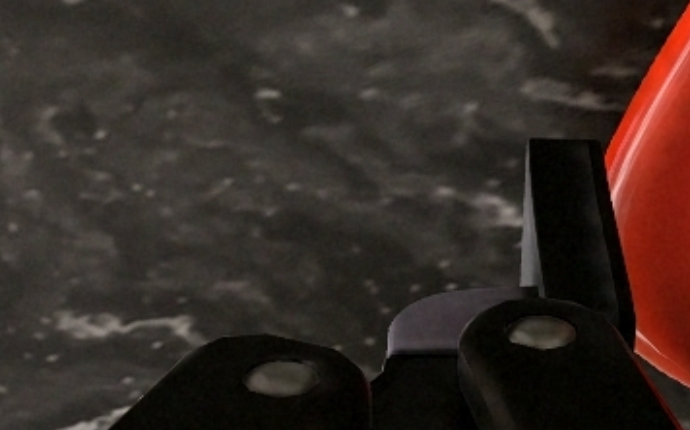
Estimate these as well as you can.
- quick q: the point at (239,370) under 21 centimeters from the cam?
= yep
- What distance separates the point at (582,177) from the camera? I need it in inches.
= 6.0
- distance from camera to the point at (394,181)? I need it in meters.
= 0.244
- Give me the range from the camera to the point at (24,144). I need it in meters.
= 0.240
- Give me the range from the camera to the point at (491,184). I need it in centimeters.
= 24.4
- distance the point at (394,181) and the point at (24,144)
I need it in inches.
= 2.0
